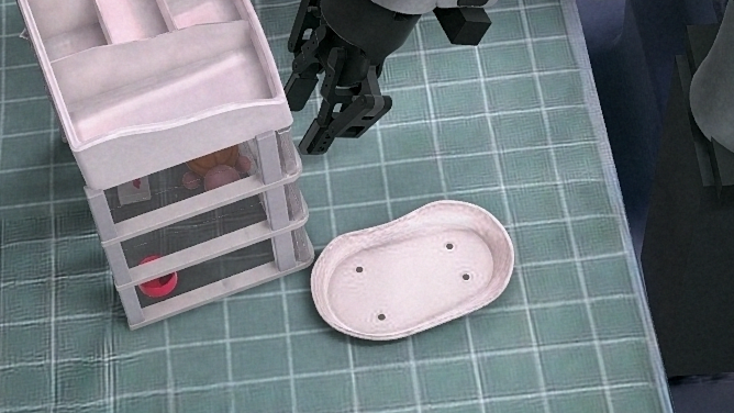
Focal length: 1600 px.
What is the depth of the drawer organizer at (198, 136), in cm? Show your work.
Real span: about 16.3 cm
Edges: (61, 137), (275, 64)
Span in pixels = sqrt((275 - 61)^2 + (137 - 64)^2) = 226 px
Depth = focal length * real span / span in pixels = 1600 * 16.3 / 226 = 115.4 cm
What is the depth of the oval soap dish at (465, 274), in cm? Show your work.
Real span: about 16.5 cm
Edges: (315, 306), (509, 236)
Span in pixels = sqrt((509 - 315)^2 + (306 - 236)^2) = 206 px
Depth = focal length * real span / span in pixels = 1600 * 16.5 / 206 = 128.2 cm
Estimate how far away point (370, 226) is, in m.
1.315
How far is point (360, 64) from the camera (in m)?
1.235
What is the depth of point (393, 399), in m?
1.223
